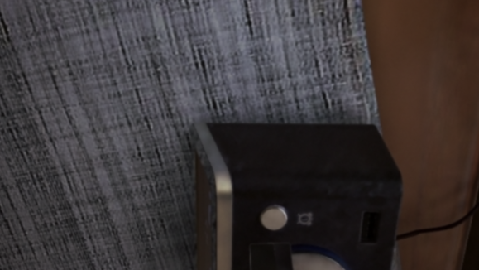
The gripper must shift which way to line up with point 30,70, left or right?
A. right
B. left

B

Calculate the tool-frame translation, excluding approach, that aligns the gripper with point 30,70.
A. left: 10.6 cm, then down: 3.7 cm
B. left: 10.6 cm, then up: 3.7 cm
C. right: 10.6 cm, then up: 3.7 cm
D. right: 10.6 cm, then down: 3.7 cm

B

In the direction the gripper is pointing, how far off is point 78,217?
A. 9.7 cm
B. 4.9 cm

A

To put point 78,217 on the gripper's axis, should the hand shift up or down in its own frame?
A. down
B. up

A

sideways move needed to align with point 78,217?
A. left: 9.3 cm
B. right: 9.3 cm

A

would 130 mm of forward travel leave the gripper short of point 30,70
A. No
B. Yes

A

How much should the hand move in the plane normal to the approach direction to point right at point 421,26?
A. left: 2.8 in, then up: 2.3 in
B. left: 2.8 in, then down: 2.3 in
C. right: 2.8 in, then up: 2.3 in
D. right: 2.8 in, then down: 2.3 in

C

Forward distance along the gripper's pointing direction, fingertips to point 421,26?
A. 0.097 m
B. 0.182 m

A

